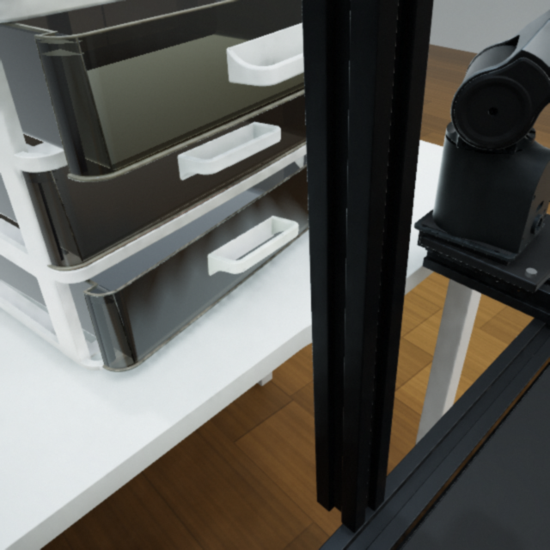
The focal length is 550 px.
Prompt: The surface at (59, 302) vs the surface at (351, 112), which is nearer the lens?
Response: surface at (351, 112)

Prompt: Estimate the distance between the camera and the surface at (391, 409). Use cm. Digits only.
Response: 28.8

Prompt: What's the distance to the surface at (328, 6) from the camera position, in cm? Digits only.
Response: 16.9

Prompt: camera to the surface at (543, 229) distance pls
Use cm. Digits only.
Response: 52.3

